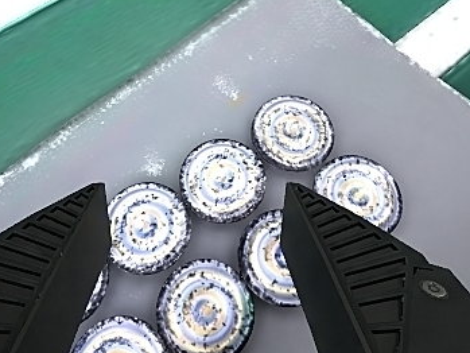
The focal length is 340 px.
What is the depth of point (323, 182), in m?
0.181
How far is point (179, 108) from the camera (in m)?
0.204
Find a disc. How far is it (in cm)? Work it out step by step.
Position in the image: (186, 319)
Opposite edges: (156, 313), (254, 313)
Apparent size = 254 − 156 = 98 px
Actual size ≈ 4.7 cm
Depth = focal length × actual size ÷ apparent size = 340 × 4.7 ÷ 98 = 16.3 cm
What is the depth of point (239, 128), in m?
0.200
